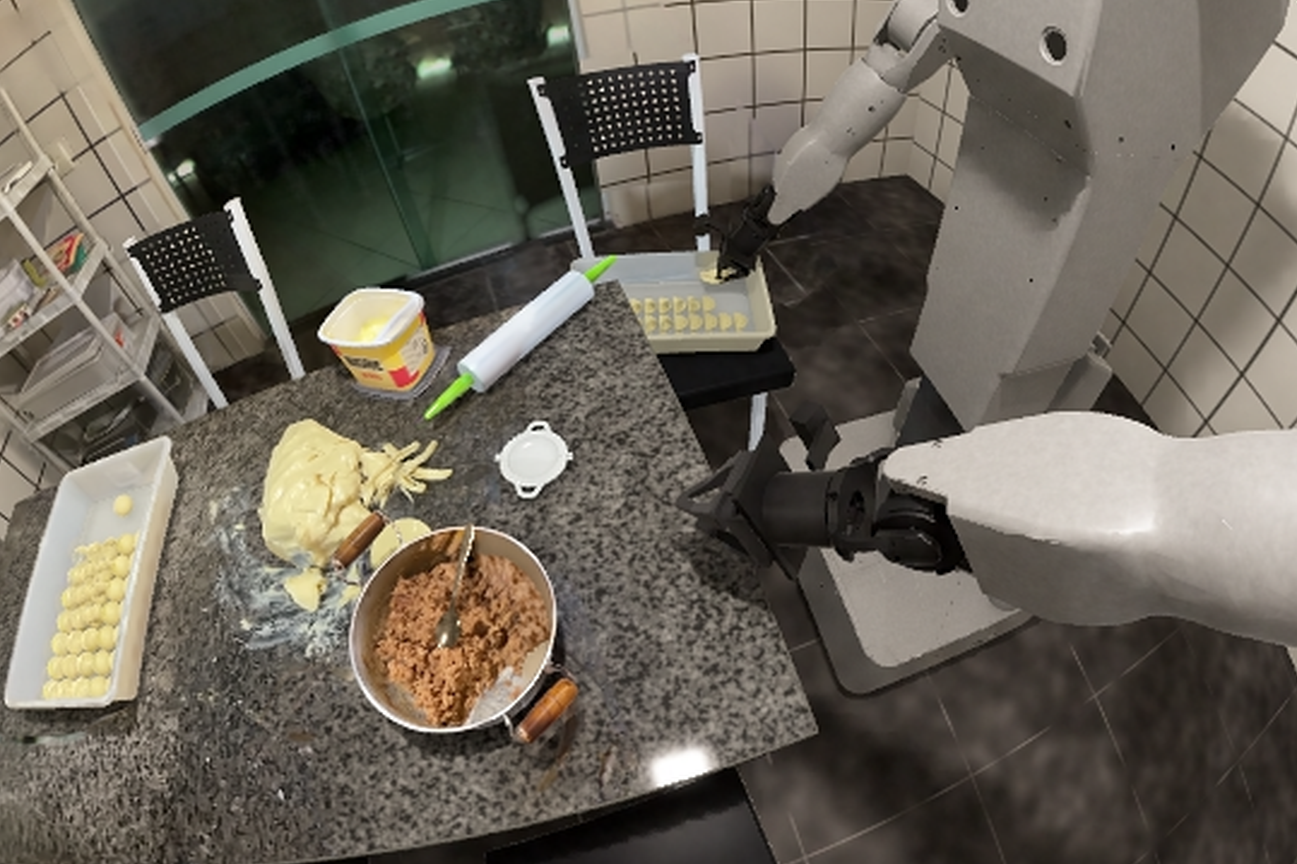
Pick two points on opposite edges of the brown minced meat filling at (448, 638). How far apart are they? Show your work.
Actual span ≈ 16.9 cm
Edge pixels: (387, 697), (521, 570)
Apparent span = √((521 - 387)² + (697 - 570)²) = 185 px
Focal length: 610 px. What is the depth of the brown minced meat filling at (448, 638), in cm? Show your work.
Depth = focal length × actual span / apparent span = 610 × 16.9 / 185 = 55.7 cm
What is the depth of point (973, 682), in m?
1.065
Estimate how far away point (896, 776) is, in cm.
100.5
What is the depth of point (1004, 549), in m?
0.267
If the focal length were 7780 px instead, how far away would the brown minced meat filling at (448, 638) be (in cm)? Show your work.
Depth = focal length × actual span / apparent span = 7780 × 16.9 / 185 = 710.7 cm
